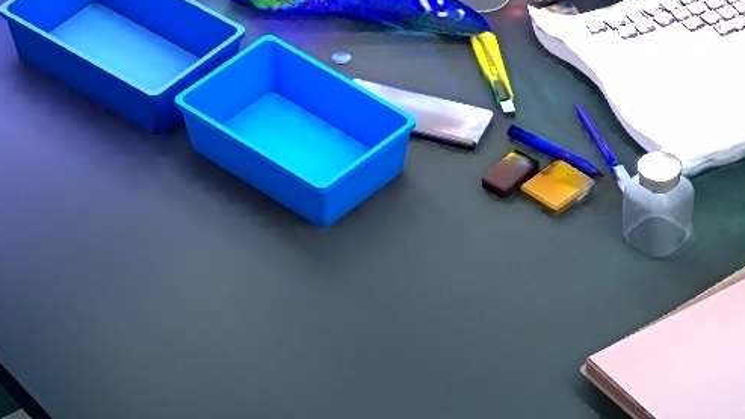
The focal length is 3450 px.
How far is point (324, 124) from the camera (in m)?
4.110
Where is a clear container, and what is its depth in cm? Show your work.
Pixel: (646, 209)
Opposite edges: (658, 151), (658, 257)
Apparent span = 257 - 151 = 106 px
True span ≈ 12.1 cm
Distance = focal length × true span / apparent span = 3450 × 12.1 / 106 = 393.8 cm
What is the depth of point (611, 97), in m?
4.080
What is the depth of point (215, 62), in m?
4.123
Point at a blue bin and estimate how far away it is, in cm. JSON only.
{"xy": [108, 11], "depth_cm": 429.1}
